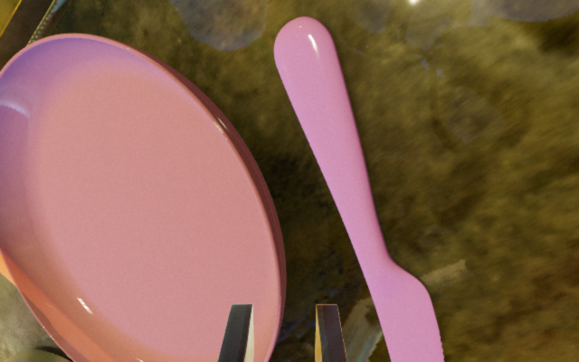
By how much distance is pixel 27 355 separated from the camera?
0.294 m

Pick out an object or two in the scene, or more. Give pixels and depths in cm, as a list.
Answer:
- plastic knife [406,298]: 16.4 cm

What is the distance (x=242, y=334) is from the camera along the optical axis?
13.2 cm

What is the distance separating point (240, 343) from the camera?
0.422 ft

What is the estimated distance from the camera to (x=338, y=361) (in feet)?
0.400

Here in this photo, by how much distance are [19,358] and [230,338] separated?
0.785ft

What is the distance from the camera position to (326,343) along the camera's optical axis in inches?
5.07

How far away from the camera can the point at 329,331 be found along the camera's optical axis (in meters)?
0.134

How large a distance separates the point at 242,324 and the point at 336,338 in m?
0.029

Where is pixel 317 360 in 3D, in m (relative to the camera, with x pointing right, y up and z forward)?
(0.009, -0.057, 0.139)

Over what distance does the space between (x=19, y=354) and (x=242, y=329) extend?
9.87 inches

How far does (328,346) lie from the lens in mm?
128

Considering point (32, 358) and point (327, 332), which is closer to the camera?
point (327, 332)

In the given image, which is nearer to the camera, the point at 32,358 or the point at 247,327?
the point at 247,327

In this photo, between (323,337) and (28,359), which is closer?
(323,337)

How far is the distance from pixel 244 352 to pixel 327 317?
29mm

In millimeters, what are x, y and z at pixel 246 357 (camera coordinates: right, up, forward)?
(-12, -51, 127)

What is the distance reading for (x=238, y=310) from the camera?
143 millimetres
